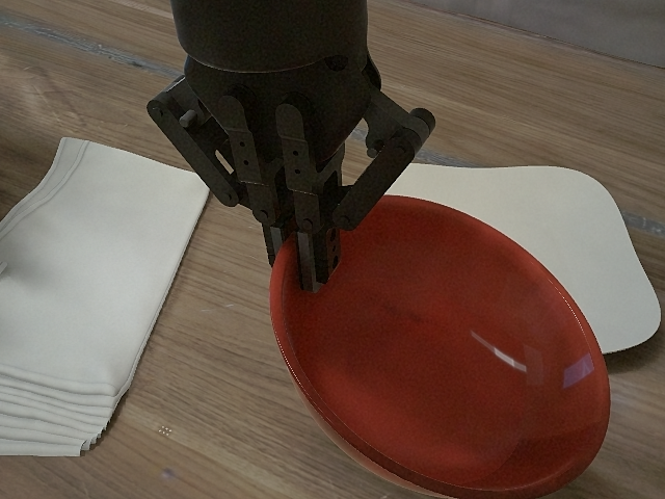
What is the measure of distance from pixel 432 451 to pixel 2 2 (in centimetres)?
77.1

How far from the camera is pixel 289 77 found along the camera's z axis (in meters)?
0.354

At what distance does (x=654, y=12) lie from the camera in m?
0.900

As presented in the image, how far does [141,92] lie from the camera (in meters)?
0.851

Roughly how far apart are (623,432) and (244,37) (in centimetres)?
38.6

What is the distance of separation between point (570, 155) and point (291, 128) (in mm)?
506

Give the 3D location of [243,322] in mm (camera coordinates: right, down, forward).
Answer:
(-62, 51, 632)

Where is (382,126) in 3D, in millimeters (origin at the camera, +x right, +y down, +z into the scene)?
(20, -49, 357)

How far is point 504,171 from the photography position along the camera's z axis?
755 millimetres

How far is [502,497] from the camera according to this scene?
1.176 feet

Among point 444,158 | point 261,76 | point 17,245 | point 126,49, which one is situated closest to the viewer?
point 261,76

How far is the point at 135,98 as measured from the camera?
2.763 feet

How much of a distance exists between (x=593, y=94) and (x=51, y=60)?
20.99 inches

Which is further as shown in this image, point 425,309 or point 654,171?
point 654,171

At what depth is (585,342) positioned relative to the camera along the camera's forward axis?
0.440m

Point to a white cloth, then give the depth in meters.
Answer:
(84, 262), 0.661 meters

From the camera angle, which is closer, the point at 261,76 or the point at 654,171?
the point at 261,76

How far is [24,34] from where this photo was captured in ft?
3.022
